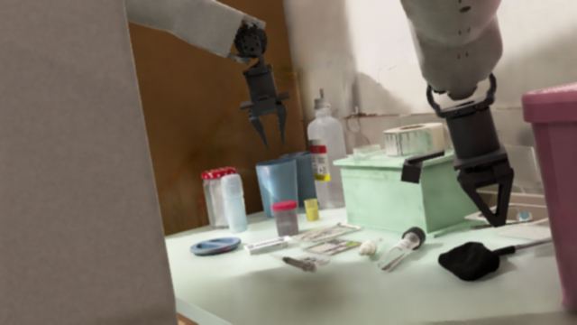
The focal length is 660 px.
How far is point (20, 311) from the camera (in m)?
0.531
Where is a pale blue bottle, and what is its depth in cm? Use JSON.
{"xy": [233, 218], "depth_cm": 130.4}
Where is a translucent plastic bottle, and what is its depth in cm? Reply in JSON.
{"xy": [329, 130], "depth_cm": 138.1}
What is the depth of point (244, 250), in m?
1.159
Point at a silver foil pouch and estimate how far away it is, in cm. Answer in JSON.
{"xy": [307, 236], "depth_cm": 117.2}
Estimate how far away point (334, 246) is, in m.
1.084
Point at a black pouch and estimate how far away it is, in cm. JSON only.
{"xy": [480, 263], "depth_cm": 82.7}
